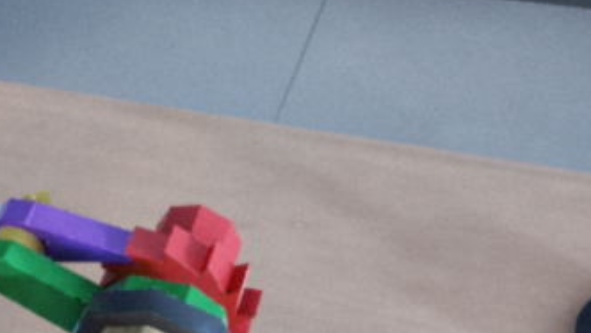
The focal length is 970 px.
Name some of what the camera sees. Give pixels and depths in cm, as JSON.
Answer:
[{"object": "purple pointed toy", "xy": [73, 243], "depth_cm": 21.1}]

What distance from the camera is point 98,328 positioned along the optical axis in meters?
0.202

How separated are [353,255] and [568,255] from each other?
0.098 metres

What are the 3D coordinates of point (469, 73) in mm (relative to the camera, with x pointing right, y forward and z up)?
(294, 1702, 157)

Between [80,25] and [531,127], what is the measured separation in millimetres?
845

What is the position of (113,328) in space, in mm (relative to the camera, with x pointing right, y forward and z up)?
(-38, 200, -34)

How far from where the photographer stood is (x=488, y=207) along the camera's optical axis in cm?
47.9

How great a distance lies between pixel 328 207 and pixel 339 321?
0.225 feet

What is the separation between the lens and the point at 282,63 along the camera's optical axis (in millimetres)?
1740

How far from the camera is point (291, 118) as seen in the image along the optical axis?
1.638 m

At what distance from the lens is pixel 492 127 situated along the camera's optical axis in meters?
1.608

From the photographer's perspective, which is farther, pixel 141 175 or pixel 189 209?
pixel 141 175

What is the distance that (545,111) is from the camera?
5.349ft

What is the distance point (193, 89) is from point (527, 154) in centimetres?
56.8

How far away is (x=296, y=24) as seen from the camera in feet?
5.965

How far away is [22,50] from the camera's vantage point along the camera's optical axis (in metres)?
1.793
